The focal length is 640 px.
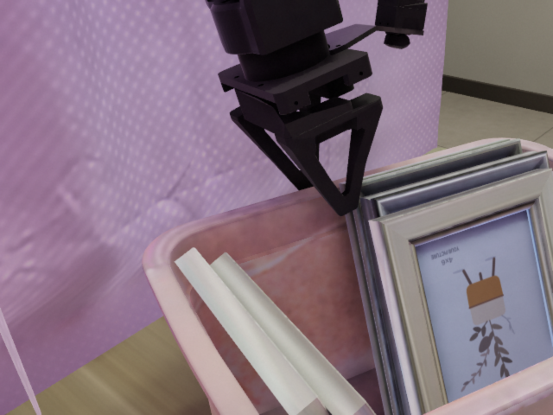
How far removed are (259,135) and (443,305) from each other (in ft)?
0.562

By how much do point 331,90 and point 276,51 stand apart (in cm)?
4.8

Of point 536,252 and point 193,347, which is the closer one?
point 193,347

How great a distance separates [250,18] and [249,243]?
155mm

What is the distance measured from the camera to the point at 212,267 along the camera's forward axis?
15.14 inches

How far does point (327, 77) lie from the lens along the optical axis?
0.372 meters

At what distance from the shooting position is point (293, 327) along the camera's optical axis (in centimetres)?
32.5

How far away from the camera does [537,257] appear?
457 mm

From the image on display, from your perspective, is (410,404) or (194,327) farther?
(410,404)

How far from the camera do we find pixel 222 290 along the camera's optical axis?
35.2 cm

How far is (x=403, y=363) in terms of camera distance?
42.6 cm

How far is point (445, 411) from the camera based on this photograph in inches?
11.04

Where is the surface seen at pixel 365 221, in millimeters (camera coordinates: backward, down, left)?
(-440, 10, -61)

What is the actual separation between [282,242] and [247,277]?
0.306 ft

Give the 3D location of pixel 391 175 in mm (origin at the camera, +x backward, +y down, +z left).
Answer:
(-447, -22, -80)

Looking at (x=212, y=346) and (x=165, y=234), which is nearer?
(x=212, y=346)

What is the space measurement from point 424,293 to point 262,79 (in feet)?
0.569

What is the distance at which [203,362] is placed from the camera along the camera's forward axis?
12.44 inches

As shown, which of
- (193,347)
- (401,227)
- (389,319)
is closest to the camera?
(193,347)

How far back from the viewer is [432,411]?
0.920 feet

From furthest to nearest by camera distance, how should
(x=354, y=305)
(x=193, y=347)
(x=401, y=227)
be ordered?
(x=354, y=305), (x=401, y=227), (x=193, y=347)

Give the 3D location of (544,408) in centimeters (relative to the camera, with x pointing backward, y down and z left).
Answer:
(-34.0, 10.6, -14.2)

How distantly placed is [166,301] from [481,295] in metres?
0.218
